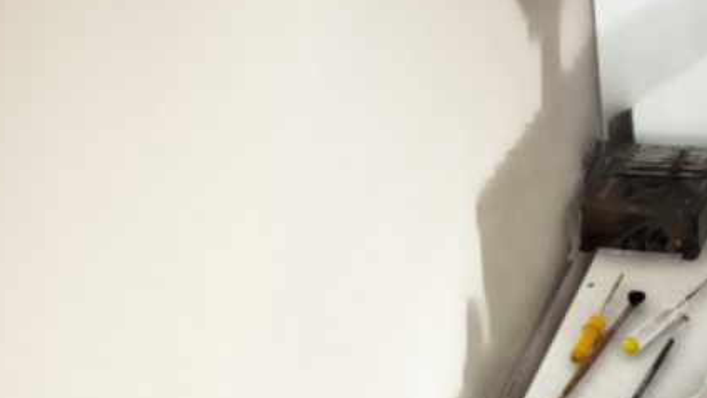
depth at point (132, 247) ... 1.56m
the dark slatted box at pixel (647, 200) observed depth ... 2.39m
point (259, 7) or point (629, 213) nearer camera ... point (259, 7)
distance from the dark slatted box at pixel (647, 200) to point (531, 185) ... 0.14m
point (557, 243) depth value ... 2.38m
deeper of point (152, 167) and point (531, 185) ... point (531, 185)
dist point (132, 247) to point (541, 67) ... 0.79m
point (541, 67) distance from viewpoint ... 2.30m
